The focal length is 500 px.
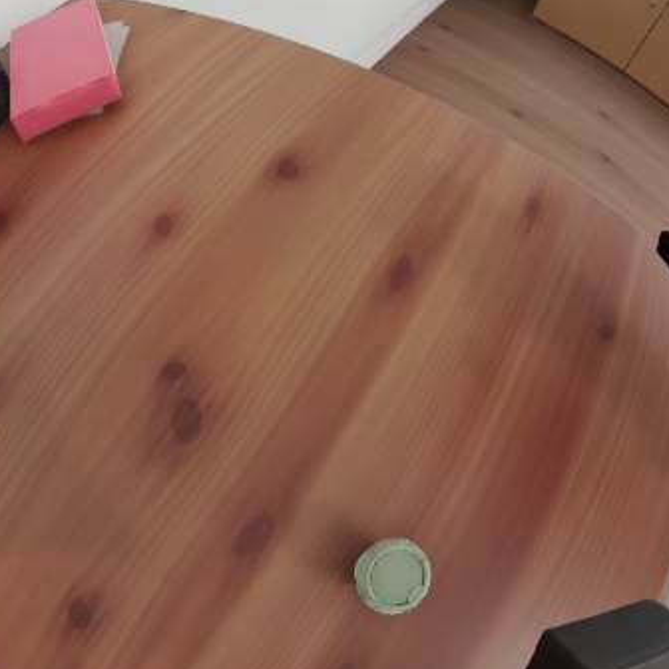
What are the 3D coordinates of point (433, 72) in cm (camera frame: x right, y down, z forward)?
(36.1, -90.9, 154.7)

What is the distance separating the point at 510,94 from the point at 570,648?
188.1 cm

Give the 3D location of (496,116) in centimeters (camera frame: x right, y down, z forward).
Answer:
(55.3, -73.4, 150.5)

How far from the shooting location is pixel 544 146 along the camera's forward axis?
149.0 centimetres

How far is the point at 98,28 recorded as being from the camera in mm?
337

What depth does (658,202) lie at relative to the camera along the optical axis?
1.515 metres

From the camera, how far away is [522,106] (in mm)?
1559

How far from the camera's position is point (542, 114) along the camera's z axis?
1.563 m

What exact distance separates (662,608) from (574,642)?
15 millimetres

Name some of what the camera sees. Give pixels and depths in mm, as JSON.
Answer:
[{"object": "pink box", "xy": [50, 54], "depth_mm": 322}]

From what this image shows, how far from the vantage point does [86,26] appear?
33.9 cm

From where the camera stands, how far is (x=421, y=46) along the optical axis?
5.272 feet

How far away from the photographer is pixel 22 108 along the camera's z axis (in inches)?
11.60
